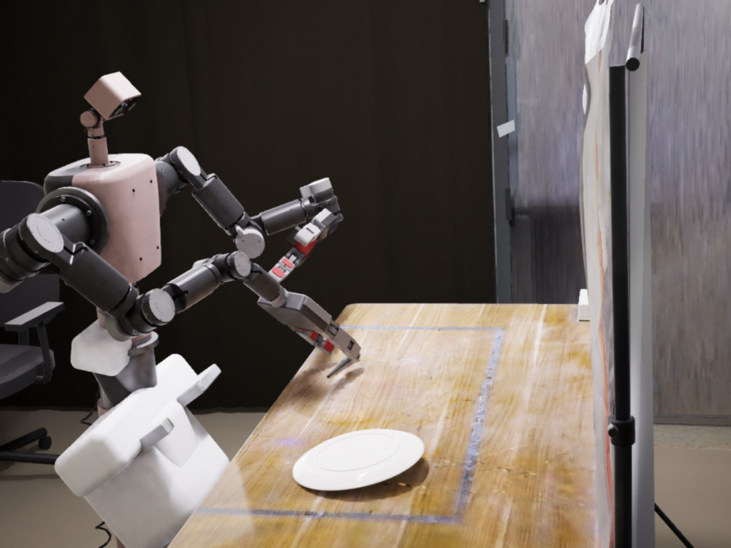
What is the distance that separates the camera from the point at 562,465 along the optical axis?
2097mm

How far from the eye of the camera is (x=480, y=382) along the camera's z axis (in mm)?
2535

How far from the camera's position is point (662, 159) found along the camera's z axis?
4152 mm

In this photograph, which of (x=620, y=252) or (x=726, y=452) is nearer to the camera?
(x=620, y=252)

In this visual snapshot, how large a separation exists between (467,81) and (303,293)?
1.08 meters

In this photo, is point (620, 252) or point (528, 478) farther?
point (528, 478)

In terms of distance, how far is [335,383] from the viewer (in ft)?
8.50

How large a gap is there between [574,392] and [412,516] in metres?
0.65

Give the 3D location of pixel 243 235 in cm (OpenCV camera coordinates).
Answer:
(-32.0, -10.2, 290.2)

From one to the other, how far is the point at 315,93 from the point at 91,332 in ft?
6.53

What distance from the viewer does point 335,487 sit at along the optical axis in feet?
6.66

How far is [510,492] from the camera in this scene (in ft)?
6.58

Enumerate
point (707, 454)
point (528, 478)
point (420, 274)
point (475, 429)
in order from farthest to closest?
point (420, 274) → point (707, 454) → point (475, 429) → point (528, 478)

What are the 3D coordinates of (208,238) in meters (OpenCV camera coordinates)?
(-0.645, -0.145, 4.520)

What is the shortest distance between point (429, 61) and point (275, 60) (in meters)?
0.59

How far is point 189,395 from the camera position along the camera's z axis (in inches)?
104.67

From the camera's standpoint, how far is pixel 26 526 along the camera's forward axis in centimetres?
386.1
